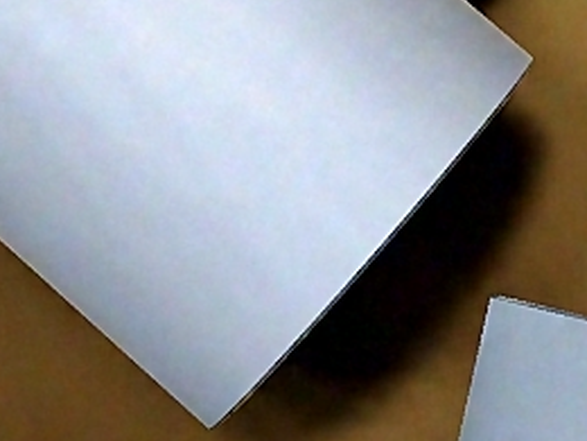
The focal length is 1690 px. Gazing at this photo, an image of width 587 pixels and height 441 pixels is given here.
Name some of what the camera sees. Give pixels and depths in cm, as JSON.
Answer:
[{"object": "light grey housing", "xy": [98, 48], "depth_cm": 17.1}]

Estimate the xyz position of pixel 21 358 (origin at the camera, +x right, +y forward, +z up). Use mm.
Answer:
(-36, 225, -18)

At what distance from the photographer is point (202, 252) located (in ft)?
0.57

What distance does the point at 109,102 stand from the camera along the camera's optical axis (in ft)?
0.56

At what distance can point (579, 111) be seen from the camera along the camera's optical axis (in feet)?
0.75

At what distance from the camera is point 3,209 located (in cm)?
18.4

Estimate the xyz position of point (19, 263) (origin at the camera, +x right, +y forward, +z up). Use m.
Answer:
(-0.036, 0.226, -0.006)

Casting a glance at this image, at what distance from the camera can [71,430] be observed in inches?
8.87

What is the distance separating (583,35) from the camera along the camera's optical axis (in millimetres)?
228

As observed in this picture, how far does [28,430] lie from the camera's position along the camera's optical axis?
0.23m

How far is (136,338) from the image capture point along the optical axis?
185 mm
